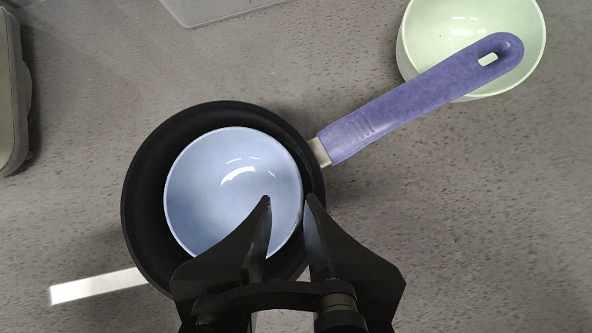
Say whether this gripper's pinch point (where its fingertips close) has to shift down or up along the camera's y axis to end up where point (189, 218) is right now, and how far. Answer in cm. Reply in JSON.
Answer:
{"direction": "down", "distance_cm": 3.1}

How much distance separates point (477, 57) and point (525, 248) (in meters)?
0.228

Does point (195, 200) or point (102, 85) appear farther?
point (102, 85)

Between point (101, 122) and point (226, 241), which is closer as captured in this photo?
point (226, 241)

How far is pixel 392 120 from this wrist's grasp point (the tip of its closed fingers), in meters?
0.097

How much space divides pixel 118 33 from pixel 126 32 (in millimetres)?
12

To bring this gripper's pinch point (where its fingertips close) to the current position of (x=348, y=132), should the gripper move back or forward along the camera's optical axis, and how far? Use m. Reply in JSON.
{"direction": "forward", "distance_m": 0.031}

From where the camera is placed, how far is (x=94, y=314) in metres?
0.236

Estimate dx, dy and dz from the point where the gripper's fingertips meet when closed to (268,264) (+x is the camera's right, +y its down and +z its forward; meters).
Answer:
(-0.025, 0.081, 0.079)

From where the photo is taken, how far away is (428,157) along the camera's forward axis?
0.233 metres

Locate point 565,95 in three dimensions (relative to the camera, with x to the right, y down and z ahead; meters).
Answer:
(0.323, -0.084, 0.231)

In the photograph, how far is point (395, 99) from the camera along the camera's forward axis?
0.143 metres

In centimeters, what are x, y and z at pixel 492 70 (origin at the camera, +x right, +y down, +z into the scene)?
(14.2, -6.9, 13.9)

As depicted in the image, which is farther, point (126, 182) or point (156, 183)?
point (156, 183)

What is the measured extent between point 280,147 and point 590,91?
376 millimetres

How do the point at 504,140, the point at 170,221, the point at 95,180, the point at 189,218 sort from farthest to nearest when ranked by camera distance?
the point at 95,180, the point at 504,140, the point at 189,218, the point at 170,221

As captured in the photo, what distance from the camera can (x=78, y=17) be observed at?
273mm

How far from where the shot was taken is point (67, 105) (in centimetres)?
26.2

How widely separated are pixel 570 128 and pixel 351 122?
11.40 inches

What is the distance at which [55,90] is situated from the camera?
0.868ft

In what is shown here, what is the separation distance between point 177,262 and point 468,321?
12.41 inches

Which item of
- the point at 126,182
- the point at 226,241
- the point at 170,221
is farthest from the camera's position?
the point at 170,221

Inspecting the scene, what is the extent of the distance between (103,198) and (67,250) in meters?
0.078

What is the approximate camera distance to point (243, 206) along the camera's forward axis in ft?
0.759

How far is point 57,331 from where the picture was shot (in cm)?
23.6

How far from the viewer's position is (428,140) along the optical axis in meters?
0.234

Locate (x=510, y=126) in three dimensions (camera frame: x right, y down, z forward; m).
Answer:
(0.257, -0.048, 0.231)
